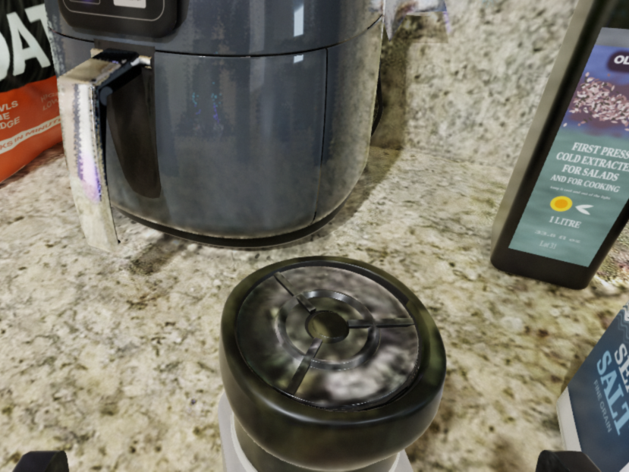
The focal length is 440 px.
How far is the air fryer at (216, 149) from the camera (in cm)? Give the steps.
Physical size ≈ 17.7 cm
Endpoints: (62, 137), (320, 158)
Apparent size = √((320 - 62)² + (158 - 137)²) = 259 px
Depth = focal length × physical size / apparent size = 440 × 17.7 / 259 = 30.1 cm
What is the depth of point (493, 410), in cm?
26.8
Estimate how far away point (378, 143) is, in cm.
54.8
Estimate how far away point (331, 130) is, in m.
0.329
